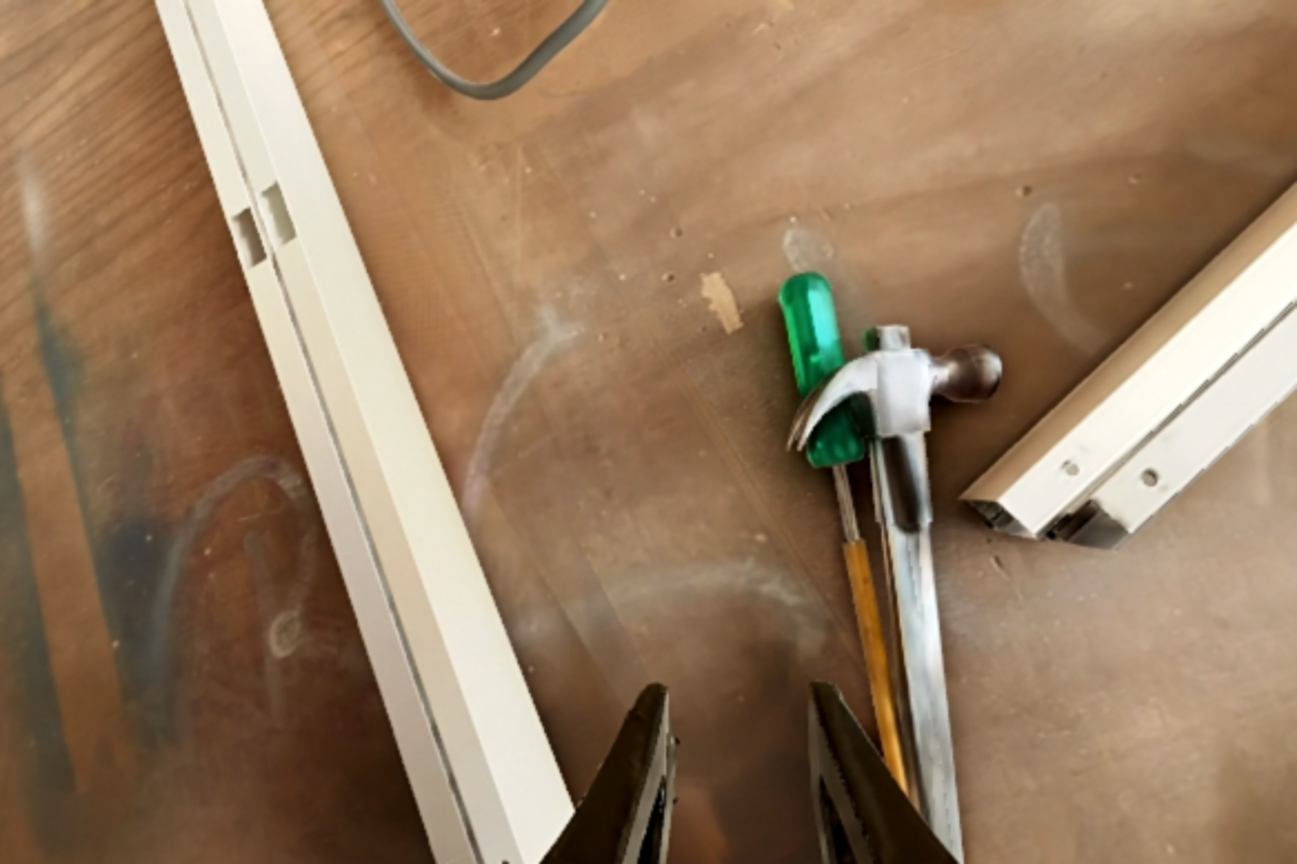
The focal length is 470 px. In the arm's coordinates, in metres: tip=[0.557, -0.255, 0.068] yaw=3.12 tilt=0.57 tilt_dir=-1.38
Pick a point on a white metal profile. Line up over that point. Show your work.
White metal profile: pixel (1235, 289)
Going straight down, the gripper lands at: (769, 581)
Offset right in the image ≈ 0.175 m
Offset up in the image ≈ 0.111 m
Image right, in the arm's axes = (cos(yaw), sin(yaw)) = (cos(3.12), sin(3.12)) = (-1.000, 0.022)
Image up, in the arm's axes = (-sin(yaw), cos(yaw)) = (-0.022, -1.000)
Move = offset right × image right + offset up × image up = 0.175 × (-1.000, 0.022) + 0.111 × (-0.022, -1.000) = (-0.177, -0.107) m
New position = tip + move = (0.557, -0.255) + (-0.177, -0.107) = (0.380, -0.362) m
Distance to move = √((-0.177)² + (-0.107)²) = 0.207 m
Lined up already (within 0.02 m)? 0.207 ≥ 0.02, so no
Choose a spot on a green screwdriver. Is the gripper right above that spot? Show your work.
Green screwdriver: pixel (838, 438)
Going straight down, the gripper lands at: (769, 581)
Offset right in the image ≈ 0.034 m
Offset up in the image ≈ 0.066 m
Image right, in the arm's axes = (cos(yaw), sin(yaw)) = (cos(3.12), sin(3.12)) = (-1.000, 0.022)
Image up, in the arm's axes = (-sin(yaw), cos(yaw)) = (-0.022, -1.000)
Move = offset right × image right + offset up × image up = 0.034 × (-1.000, 0.022) + 0.066 × (-0.022, -1.000) = (-0.035, -0.065) m
New position = tip + move = (0.557, -0.255) + (-0.035, -0.065) = (0.522, -0.320) m
Distance to move = √((-0.035)² + (-0.065)²) = 0.074 m
Lined up (within 0.02 m)? 0.074 ≥ 0.02, so no
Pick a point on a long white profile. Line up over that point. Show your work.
Long white profile: pixel (1133, 478)
Going straight down, the gripper lands at: (769, 581)
Offset right in the image ≈ 0.134 m
Offset up in the image ≈ 0.044 m
Image right, in the arm's axes = (cos(yaw), sin(yaw)) = (cos(3.12), sin(3.12)) = (-1.000, 0.022)
Image up, in the arm's axes = (-sin(yaw), cos(yaw)) = (-0.022, -1.000)
Move = offset right × image right + offset up × image up = 0.134 × (-1.000, 0.022) + 0.044 × (-0.022, -1.000) = (-0.135, -0.041) m
New position = tip + move = (0.557, -0.255) + (-0.135, -0.041) = (0.422, -0.296) m
Distance to move = √((-0.135)² + (-0.041)²) = 0.141 m
Lined up already (within 0.02 m)? 0.141 ≥ 0.02, so no
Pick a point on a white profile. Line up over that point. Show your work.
White profile: pixel (243, 65)
Going straight down, the gripper lands at: (769, 581)
Offset right in the image ≈ -0.299 m
Offset up in the image ≈ 0.307 m
Image right, in the arm's axes = (cos(yaw), sin(yaw)) = (cos(3.12), sin(3.12)) = (-1.000, 0.022)
Image up, in the arm's axes = (-sin(yaw), cos(yaw)) = (-0.022, -1.000)
Move = offset right × image right + offset up × image up = -0.299 × (-1.000, 0.022) + 0.307 × (-0.022, -1.000) = (0.292, -0.314) m
New position = tip + move = (0.557, -0.255) + (0.292, -0.314) = (0.849, -0.569) m
Distance to move = √(0.292² + (-0.314)²) = 0.429 m
Lined up already (within 0.02 m)? 0.429 ≥ 0.02, so no
